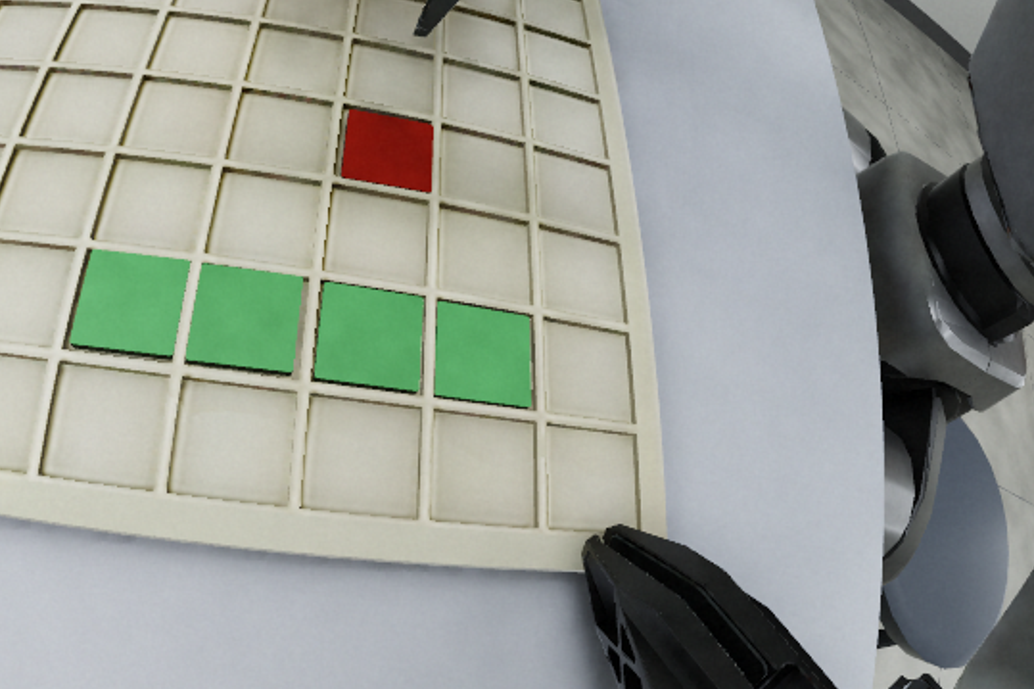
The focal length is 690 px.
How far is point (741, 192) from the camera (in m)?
0.228
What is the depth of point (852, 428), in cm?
20.9
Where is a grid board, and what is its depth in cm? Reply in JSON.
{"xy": [133, 102], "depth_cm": 16.5}
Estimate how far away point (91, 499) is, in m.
0.133
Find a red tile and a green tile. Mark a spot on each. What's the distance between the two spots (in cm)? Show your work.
Red tile: at (411, 160), depth ≈ 18.1 cm
Green tile: at (359, 319), depth ≈ 16.2 cm
Gap across the image ≈ 4.8 cm
Depth gap = 18.1 − 16.2 = 1.9 cm
Total distance = √(gap across the image² + depth gap²) = √(4.8² + 1.9²) = 5.2 cm
